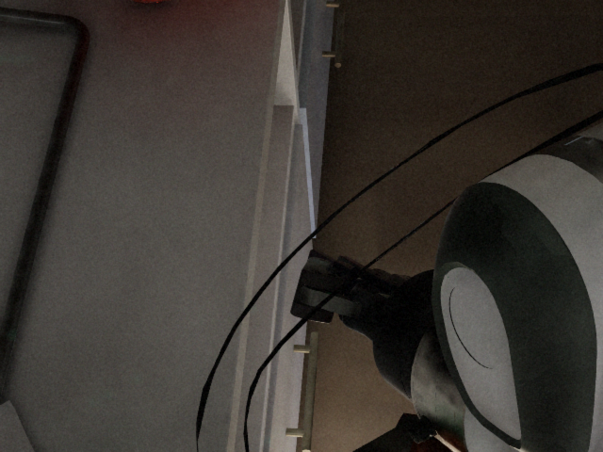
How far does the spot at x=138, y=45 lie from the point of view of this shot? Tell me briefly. Approximately 32.0in.
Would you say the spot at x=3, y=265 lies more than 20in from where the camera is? Yes.
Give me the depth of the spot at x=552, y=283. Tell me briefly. Around 12.4in.
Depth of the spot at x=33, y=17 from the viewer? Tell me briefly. Roughly 32.0in.
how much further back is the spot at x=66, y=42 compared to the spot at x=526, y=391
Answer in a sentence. The spot at x=66, y=42 sits 19.2in further back.
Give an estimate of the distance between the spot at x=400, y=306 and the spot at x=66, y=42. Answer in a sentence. It comes to 17.9in.
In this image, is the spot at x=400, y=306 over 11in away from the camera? Yes.
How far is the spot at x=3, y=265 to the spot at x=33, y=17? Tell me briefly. About 9.3in.
